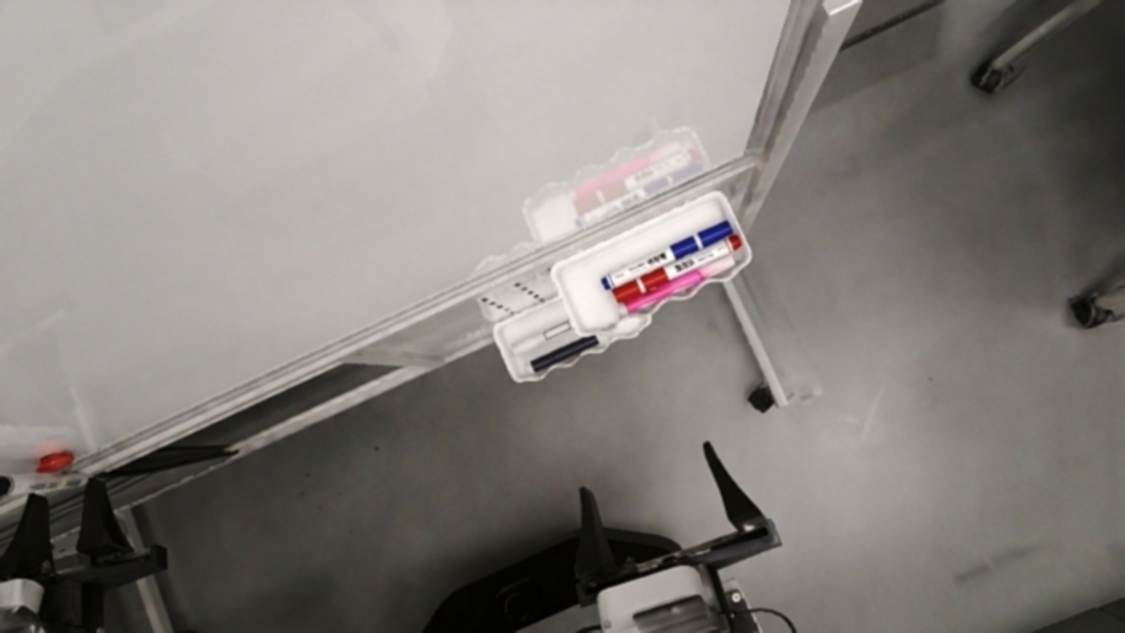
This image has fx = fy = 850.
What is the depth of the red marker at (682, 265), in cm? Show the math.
Real span ≈ 14.2 cm
Opposite edges: (614, 297), (739, 239)
Span in pixels = √((739 - 614)² + (297 - 239)²) = 138 px
Depth = focal length · real span / span in pixels = 850 · 14.2 / 138 = 87.5 cm
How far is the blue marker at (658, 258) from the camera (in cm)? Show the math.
Real span ≈ 14.6 cm
Opposite edges: (602, 285), (730, 226)
Span in pixels = √((730 - 602)² + (285 - 226)²) = 141 px
Depth = focal length · real span / span in pixels = 850 · 14.6 / 141 = 88.0 cm
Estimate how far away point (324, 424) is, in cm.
160.6
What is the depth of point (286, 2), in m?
0.263
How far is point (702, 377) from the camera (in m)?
1.526
